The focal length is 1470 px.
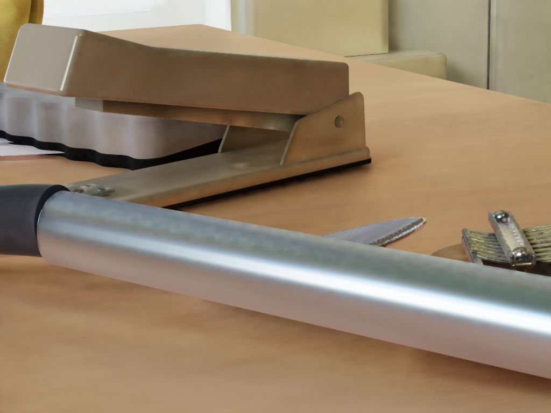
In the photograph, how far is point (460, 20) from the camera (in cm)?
114.5

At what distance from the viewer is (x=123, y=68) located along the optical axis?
0.45 metres

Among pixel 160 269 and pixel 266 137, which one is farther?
pixel 266 137

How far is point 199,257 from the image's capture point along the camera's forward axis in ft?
1.10

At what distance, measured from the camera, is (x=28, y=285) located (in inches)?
15.47

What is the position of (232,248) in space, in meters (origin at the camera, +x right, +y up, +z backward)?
(-0.010, -0.010, -0.332)

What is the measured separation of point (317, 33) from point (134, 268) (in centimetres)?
74.2

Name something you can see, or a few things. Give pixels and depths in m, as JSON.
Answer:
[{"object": "spatula", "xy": [77, 236], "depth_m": 0.351}, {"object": "stapler", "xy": [292, 121], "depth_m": 0.518}, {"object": "white paper", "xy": [6, 149], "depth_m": 0.570}]

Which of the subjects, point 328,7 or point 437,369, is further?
point 328,7

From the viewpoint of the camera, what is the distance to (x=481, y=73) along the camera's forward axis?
1.16m

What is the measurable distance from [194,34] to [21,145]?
0.37 m

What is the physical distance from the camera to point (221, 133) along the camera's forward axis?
21.70 inches

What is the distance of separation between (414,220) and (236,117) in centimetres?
13.4

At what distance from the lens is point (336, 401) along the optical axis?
0.30 m

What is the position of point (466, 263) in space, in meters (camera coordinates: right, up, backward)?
(0.041, -0.012, -0.314)

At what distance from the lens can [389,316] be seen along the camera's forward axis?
1.029ft

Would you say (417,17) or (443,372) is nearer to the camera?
(443,372)

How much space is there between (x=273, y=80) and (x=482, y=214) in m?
0.09
